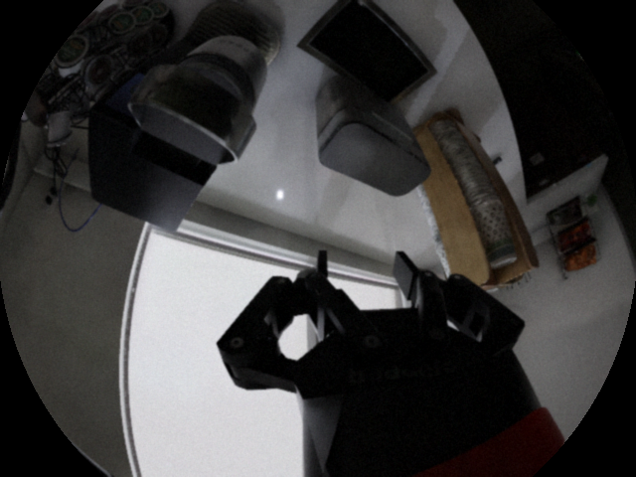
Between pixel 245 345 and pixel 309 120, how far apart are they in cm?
58.5

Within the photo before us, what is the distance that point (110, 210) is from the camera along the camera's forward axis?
560 mm

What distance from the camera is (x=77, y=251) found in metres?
0.428

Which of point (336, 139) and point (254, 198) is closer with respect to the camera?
point (336, 139)

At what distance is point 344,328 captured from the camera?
77mm

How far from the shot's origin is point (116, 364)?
40.4 cm

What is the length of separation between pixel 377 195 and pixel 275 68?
59.5 cm

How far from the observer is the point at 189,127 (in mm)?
187

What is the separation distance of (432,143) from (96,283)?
1098 millimetres

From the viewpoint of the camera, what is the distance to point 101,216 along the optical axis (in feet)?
1.736

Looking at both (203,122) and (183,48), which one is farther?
(183,48)

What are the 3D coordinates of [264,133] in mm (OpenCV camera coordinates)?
(-150, -296, 564)

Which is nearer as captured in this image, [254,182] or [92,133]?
[92,133]

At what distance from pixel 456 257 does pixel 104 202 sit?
70.8 centimetres

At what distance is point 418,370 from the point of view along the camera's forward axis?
60mm

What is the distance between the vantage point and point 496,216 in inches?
13.22

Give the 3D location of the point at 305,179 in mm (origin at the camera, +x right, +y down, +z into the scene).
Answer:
(-43, -205, 748)

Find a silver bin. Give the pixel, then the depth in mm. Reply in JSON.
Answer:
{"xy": [359, 149], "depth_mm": 369}
